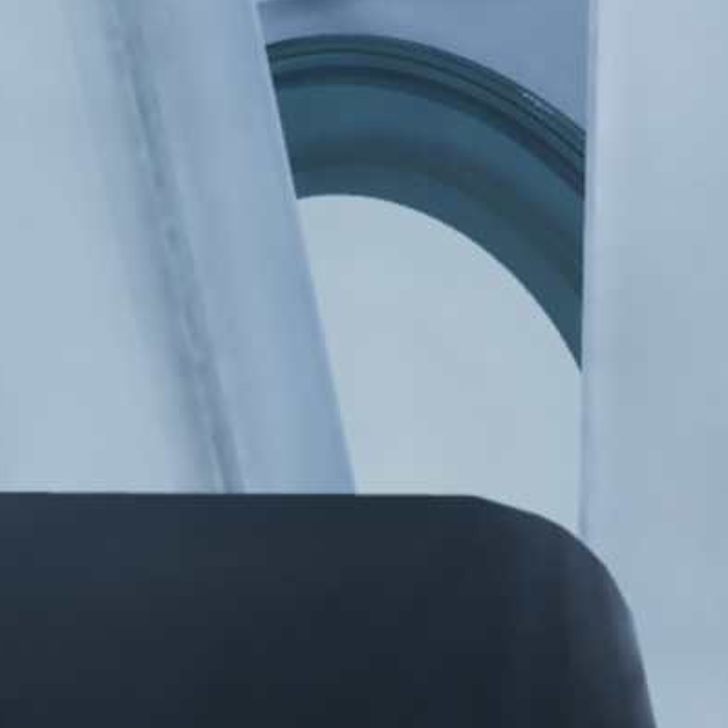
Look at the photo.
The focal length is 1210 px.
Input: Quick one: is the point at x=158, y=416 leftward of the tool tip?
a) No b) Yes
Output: b
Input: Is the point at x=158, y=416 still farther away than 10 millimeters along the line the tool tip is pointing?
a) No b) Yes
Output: b
